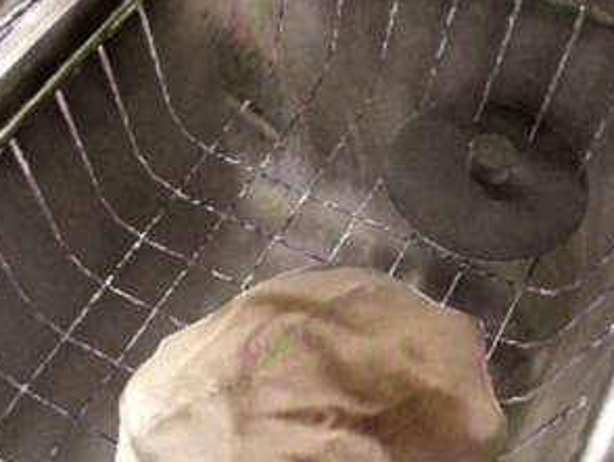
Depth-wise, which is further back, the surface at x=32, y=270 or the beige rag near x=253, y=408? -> surface at x=32, y=270
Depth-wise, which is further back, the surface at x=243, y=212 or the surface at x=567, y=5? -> surface at x=243, y=212
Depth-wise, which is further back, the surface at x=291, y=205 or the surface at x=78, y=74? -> surface at x=291, y=205
